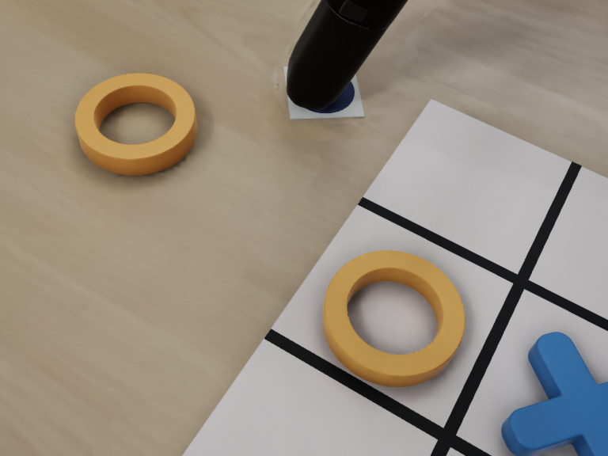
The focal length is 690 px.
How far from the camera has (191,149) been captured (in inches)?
9.73

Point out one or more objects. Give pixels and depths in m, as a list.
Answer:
- orange circle [345,336]: 0.197 m

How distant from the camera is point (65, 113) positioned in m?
0.253

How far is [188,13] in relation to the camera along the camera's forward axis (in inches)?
11.37

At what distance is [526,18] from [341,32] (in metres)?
0.117

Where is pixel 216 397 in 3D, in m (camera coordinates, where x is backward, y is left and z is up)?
(-0.196, 0.025, -0.048)

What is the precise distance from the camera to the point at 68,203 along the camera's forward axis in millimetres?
230

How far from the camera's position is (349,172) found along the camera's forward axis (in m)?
0.246

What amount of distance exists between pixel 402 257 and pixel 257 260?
0.047 m

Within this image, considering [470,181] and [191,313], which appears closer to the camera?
[191,313]

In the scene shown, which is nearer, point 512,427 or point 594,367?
point 512,427

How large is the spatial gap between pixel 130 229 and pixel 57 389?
5.6 cm

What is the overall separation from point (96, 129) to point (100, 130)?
1.3 centimetres

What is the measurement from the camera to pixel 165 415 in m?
0.192

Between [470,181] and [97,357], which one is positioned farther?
[470,181]

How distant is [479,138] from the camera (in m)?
0.255

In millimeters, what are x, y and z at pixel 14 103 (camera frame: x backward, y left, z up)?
(-254, 107, 46)

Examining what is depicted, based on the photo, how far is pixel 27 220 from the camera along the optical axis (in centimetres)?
22.5
